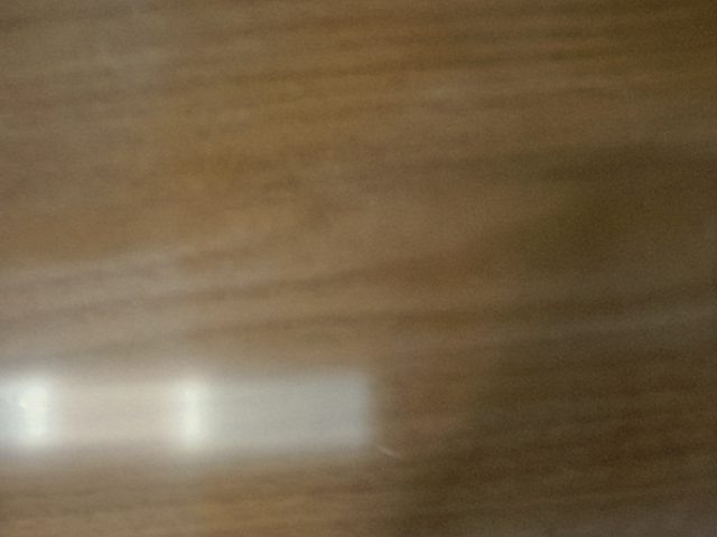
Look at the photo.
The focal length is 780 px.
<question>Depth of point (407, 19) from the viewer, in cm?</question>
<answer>18.6 cm.</answer>
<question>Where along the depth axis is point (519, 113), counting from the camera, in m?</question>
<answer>0.186 m.</answer>
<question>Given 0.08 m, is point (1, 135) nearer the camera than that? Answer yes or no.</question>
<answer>No.</answer>
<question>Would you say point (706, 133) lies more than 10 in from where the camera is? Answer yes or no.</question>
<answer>No.</answer>
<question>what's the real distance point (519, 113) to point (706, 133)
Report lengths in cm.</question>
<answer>4.5 cm.</answer>
